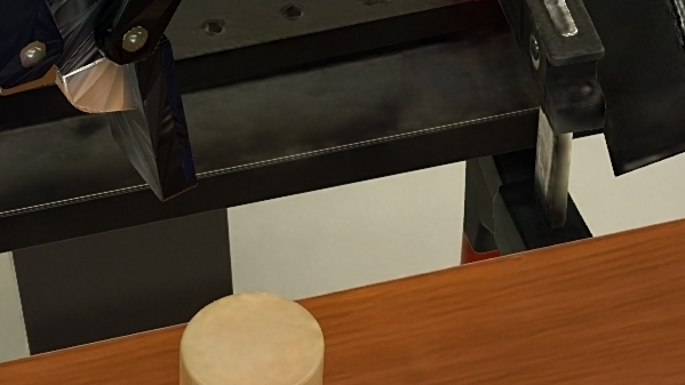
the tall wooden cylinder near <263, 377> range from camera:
457 mm.
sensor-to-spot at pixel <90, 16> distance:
355 mm.
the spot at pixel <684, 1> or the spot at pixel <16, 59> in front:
The spot at pixel <16, 59>.
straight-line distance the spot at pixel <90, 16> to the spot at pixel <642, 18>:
339 mm.
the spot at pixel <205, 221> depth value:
771 mm.
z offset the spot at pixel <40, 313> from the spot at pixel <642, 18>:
117 mm.
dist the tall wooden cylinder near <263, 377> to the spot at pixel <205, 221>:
317 mm.
